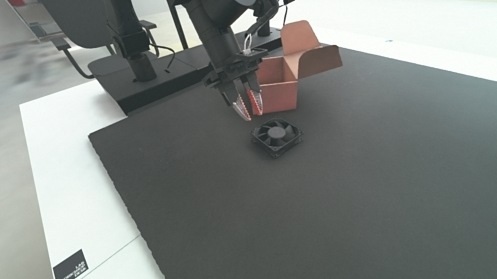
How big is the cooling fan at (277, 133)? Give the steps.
Physical size ≈ 9.8 cm
Edge pixels: (259, 147), (292, 124)
Size in the image = √((292 - 259)² + (147 - 124)²) = 40 px
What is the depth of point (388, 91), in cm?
60.7
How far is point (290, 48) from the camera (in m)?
0.604
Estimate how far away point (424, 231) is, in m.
0.310
